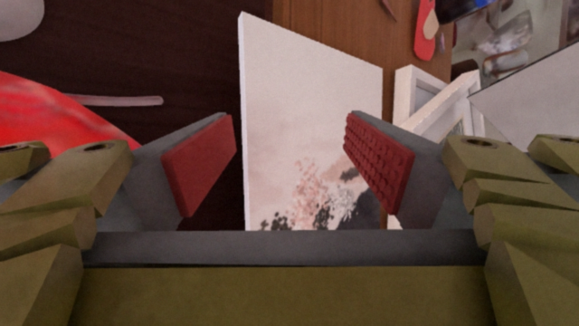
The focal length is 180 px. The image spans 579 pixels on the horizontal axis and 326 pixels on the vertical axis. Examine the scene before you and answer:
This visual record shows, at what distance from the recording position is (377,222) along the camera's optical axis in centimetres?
27.3

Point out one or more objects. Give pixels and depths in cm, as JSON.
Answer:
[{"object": "small red packet", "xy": [421, 50], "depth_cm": 32.2}, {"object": "thin pinkish rod", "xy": [133, 100], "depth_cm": 16.1}]

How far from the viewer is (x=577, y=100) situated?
7.53 inches

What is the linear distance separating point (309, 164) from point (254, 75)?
0.328ft

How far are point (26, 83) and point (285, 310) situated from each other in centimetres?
14.9

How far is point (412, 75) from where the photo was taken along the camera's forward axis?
0.27 m

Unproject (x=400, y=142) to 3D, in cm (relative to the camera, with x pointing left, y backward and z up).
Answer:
(-3.3, -5.5, 0.6)

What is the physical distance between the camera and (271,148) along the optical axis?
0.17m

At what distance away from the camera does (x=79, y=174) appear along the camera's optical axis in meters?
0.03

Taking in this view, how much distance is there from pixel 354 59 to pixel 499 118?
0.791 ft

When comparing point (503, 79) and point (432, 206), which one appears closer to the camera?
point (432, 206)

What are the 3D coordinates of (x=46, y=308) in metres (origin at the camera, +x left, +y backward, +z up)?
(0.018, -0.013, -0.010)

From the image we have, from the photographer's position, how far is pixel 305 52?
0.18 meters

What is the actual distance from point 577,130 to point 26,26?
517 mm

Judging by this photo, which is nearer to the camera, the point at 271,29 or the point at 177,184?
the point at 177,184

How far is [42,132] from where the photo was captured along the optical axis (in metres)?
0.09

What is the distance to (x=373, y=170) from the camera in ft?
0.22

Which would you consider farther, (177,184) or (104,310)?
(177,184)
